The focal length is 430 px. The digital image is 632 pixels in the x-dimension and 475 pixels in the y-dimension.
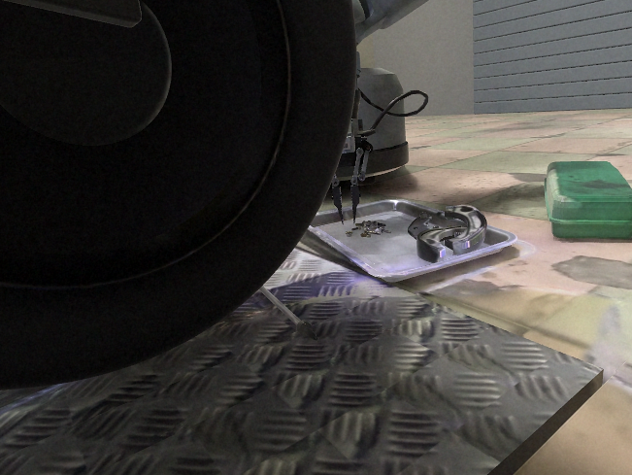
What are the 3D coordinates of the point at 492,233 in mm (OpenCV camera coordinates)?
(238, -5, 578)

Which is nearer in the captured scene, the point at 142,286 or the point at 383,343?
the point at 142,286

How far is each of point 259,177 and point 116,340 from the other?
0.562 ft

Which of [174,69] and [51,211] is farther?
[174,69]

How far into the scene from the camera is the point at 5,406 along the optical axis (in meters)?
0.347

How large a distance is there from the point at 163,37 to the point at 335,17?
0.482 ft

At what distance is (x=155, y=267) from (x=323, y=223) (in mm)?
434

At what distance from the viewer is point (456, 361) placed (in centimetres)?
34.5

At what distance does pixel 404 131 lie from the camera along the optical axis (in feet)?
3.080

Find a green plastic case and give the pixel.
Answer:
(611, 199)

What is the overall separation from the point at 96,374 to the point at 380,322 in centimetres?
24.3

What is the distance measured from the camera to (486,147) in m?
1.440

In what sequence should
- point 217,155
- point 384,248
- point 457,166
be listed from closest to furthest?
point 217,155 → point 384,248 → point 457,166

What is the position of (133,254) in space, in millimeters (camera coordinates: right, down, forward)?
(-145, 13, 349)

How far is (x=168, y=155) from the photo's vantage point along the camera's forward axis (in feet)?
1.148

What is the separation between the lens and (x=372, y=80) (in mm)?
842

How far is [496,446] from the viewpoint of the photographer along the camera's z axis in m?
0.261

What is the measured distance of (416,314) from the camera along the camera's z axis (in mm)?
425

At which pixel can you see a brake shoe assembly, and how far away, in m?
[426, 245], 0.537 m
